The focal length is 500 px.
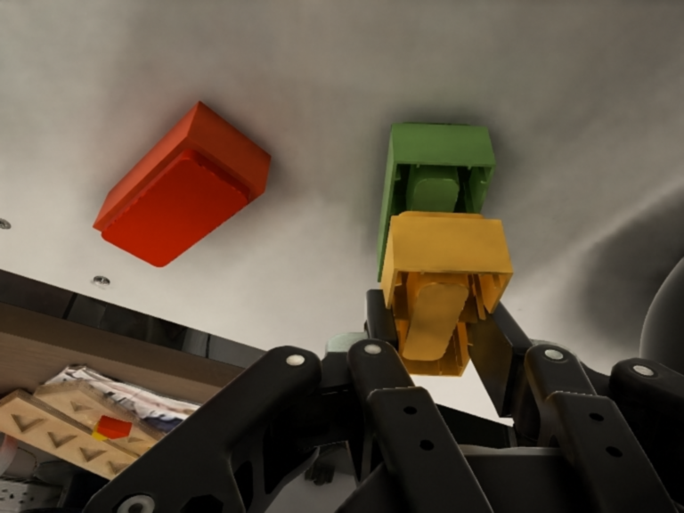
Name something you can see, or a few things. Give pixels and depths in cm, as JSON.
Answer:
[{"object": "yellow toy brick", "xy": [417, 280], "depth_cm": 14.5}, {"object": "red toy block", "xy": [143, 210], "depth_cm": 17.4}, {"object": "wooden block", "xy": [77, 404], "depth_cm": 55.4}, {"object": "printed packet", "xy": [173, 409], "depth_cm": 56.7}]

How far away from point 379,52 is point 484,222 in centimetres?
6.1

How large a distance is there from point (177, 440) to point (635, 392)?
3.82 inches

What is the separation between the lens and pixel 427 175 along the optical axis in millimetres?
162

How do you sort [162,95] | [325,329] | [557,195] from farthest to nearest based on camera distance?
1. [325,329]
2. [557,195]
3. [162,95]

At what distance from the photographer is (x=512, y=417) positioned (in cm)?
13.0

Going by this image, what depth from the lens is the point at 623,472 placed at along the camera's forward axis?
0.078m

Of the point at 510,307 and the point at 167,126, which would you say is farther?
the point at 510,307

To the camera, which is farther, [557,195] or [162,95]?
[557,195]

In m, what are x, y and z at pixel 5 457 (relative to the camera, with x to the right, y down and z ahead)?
(-0.397, 0.237, 0.589)

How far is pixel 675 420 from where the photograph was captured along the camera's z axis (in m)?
0.116

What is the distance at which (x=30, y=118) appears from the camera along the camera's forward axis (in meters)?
0.175

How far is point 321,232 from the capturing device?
0.216 metres

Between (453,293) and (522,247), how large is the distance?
9.2 centimetres

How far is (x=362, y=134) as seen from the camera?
0.576 feet

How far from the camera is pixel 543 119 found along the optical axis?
0.168 m

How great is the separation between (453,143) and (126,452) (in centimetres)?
65.1

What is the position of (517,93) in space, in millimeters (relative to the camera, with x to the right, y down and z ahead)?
(56, -53, 161)
